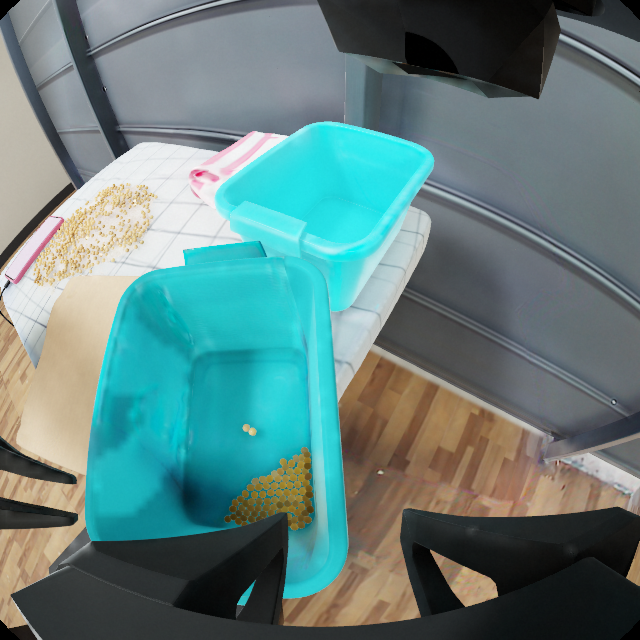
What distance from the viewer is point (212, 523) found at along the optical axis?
191 millimetres

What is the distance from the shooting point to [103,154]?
942 mm

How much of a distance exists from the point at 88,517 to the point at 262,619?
128 millimetres

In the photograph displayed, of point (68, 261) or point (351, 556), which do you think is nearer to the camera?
point (68, 261)

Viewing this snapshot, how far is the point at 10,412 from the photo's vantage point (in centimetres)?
93.6

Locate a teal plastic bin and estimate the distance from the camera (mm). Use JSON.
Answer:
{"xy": [173, 415], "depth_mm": 215}

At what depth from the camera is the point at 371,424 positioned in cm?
95.6

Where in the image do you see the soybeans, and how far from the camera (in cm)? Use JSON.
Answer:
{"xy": [306, 474], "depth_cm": 20.8}

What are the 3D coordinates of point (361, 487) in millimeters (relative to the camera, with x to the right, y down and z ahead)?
(131, 531, 852)

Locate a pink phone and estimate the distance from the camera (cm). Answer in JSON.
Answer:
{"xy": [52, 227], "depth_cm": 38.7}

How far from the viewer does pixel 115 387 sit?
0.15 meters

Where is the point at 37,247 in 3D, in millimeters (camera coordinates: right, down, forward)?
(-508, -130, 364)

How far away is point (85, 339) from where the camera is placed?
0.28 meters

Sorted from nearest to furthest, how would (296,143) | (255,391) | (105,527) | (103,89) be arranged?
(105,527) < (255,391) < (296,143) < (103,89)

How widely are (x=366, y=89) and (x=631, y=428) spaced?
98.5 centimetres

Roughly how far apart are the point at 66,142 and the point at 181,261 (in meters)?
1.68

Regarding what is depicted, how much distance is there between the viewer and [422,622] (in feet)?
0.06

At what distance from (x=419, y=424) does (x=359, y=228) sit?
815 millimetres

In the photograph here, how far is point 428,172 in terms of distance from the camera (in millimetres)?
244

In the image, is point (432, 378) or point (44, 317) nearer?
point (44, 317)
